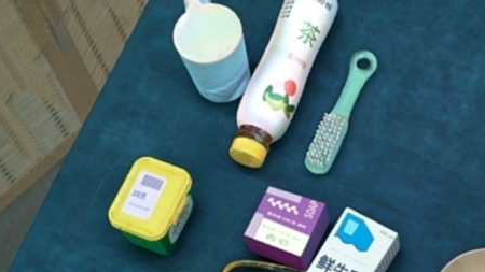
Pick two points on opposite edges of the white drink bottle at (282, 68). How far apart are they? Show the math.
True size ≈ 5.6 cm
Endpoints: (261, 59), (306, 78)
Apparent size = √((306 - 261)² + (78 - 59)²) = 49 px
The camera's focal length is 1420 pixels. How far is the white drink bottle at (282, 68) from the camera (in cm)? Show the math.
Depth = focal length · true size / apparent size = 1420 · 5.6 / 49 = 162.3 cm
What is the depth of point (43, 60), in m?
2.198
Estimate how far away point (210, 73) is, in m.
1.573
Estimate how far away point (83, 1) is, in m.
2.246
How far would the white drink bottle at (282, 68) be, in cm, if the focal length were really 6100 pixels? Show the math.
Depth = focal length · true size / apparent size = 6100 · 5.6 / 49 = 697.1 cm
